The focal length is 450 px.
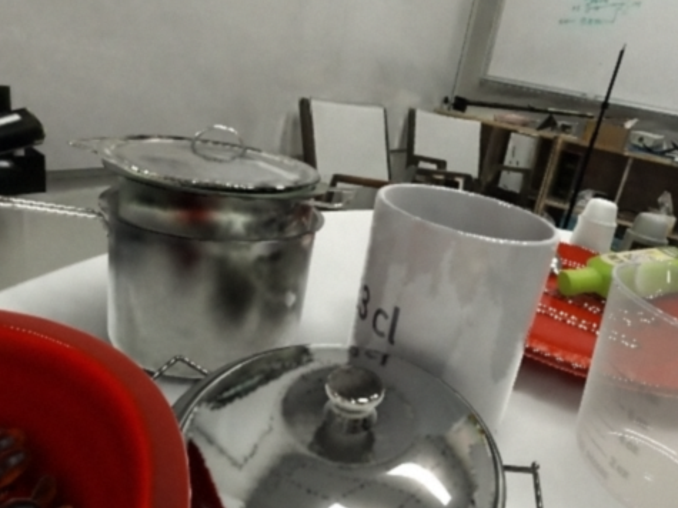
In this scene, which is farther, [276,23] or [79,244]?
[276,23]

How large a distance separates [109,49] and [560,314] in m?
1.039

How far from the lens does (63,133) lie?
98.5cm

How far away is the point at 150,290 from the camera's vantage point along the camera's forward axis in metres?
0.198

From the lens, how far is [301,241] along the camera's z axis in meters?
0.213

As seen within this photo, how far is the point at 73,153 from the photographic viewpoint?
101.5cm

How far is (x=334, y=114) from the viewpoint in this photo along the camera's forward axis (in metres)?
1.549

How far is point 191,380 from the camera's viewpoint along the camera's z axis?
21.4 cm

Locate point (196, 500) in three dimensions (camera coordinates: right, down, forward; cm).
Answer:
(-3.1, 5.5, 11.0)

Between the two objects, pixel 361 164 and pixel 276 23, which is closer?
pixel 276 23

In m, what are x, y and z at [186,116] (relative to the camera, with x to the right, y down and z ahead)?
(-0.377, -0.354, 1.194)

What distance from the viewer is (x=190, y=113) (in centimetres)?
120.1

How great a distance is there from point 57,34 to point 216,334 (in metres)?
0.961

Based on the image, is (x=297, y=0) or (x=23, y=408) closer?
(x=23, y=408)

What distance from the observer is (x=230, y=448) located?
0.118 meters

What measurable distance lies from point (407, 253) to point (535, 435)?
0.114 metres

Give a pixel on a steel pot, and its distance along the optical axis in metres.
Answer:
[219,287], 0.196 metres

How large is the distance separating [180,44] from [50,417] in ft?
3.789
